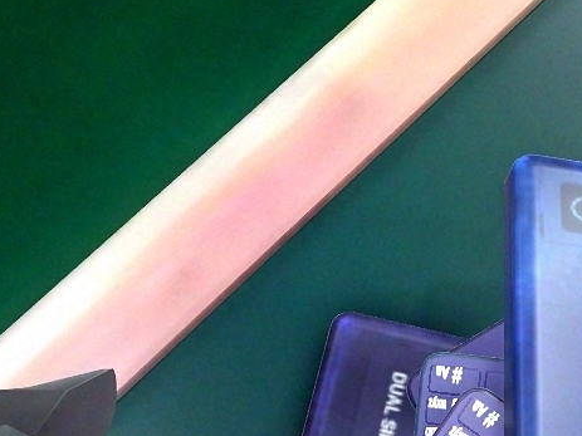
Find the depth of the point at (254, 321).
Answer: Along the camera's viewing axis, the point at (254, 321) is 41.4 centimetres out.
How far does the point at (254, 321) sit from the point at (401, 346)?
Answer: The estimated distance from the point at (254, 321) to the point at (401, 346) is 4.7 centimetres.
Estimate the distance between the camera and the point at (216, 96).
Answer: From the lens, the point at (216, 96) is about 44.9 centimetres away.
